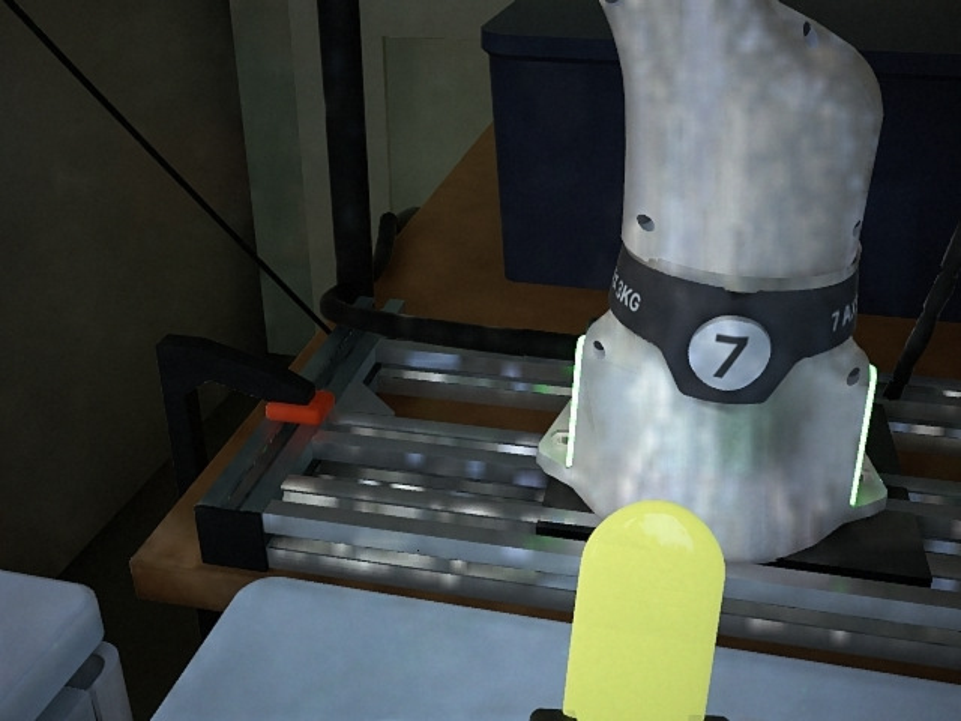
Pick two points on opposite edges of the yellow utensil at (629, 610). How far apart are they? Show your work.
True span ≈ 2.2 cm
Endpoints: (575, 604), (717, 622)
Apparent span = √((717 - 575)² + (622 - 604)²) = 143 px
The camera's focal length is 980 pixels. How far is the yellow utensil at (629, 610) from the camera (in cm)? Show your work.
Depth = focal length × true span / apparent span = 980 × 2.2 / 143 = 15.1 cm
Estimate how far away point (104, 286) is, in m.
1.94
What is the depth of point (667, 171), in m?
0.42
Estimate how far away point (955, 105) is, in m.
0.71
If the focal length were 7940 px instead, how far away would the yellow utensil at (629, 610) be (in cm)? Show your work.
Depth = focal length × true span / apparent span = 7940 × 2.2 / 143 = 122.2 cm
